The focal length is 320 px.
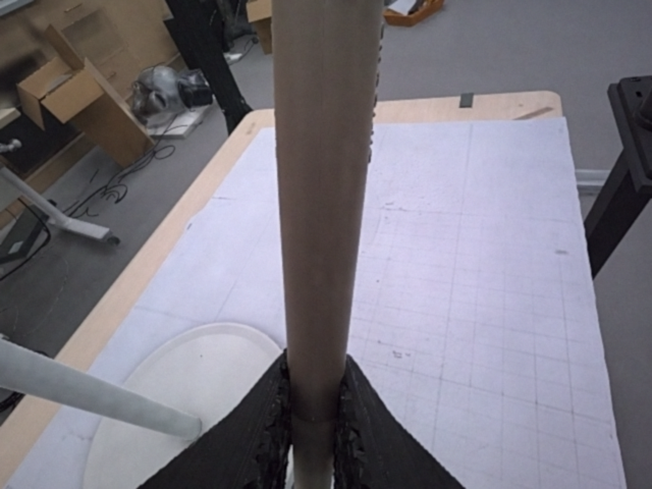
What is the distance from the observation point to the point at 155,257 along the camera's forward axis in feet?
1.645

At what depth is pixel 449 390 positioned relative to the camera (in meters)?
0.271

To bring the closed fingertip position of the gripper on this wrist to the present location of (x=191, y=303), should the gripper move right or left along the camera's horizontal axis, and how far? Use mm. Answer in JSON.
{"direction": "left", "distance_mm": 165}

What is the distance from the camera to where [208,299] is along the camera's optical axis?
0.397 metres

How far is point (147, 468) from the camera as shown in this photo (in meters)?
0.281

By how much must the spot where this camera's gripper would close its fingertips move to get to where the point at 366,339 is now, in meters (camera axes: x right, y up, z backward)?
(0.043, -0.057, -0.221)

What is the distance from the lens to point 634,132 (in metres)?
0.382

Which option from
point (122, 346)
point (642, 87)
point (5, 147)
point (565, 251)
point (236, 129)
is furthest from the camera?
point (5, 147)

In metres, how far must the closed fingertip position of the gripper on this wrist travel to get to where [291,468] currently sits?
0.214

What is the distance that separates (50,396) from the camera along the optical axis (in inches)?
6.95

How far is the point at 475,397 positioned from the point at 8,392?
5.379ft

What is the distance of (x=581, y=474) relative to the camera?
0.221 m

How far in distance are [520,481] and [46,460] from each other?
0.427 metres

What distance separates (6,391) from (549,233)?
1.742 meters

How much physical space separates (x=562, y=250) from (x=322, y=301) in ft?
1.168

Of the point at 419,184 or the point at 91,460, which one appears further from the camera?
the point at 419,184

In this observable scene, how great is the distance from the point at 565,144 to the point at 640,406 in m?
0.726

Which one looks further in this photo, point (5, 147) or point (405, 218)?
point (5, 147)

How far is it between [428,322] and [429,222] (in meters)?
0.129

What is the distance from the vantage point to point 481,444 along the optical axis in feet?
0.800

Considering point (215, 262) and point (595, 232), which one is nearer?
point (215, 262)

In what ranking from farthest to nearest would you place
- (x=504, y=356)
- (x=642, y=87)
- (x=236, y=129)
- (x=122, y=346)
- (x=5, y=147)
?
(x=5, y=147) → (x=236, y=129) → (x=642, y=87) → (x=122, y=346) → (x=504, y=356)

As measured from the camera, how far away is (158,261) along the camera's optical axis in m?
0.494

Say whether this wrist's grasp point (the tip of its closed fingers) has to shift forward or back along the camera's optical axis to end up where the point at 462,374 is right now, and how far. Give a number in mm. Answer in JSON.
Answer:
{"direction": "forward", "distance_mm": 182}

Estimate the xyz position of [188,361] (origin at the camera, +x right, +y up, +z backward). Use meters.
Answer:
(-0.144, -0.122, -0.338)

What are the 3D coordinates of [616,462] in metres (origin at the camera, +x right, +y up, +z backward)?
(0.199, -0.149, -0.220)

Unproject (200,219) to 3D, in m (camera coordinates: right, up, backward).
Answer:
(-0.195, 0.039, -0.500)
